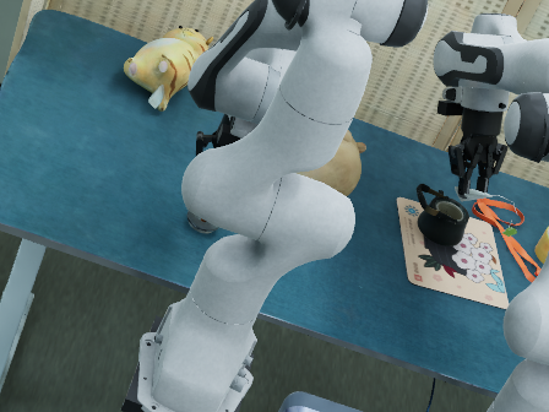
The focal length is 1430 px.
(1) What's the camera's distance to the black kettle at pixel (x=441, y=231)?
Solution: ~9.0 ft
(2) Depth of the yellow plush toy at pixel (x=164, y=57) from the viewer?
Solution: ~9.0 ft
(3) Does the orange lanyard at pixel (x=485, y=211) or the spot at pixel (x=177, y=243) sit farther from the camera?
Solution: the orange lanyard at pixel (x=485, y=211)
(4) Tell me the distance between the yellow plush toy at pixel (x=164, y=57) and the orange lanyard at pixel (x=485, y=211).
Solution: ~2.4 ft
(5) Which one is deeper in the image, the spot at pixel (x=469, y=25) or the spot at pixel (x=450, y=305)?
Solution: the spot at pixel (x=469, y=25)
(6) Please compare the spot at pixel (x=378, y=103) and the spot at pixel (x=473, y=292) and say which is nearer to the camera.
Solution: the spot at pixel (x=473, y=292)
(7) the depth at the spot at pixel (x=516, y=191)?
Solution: ~10.0 ft
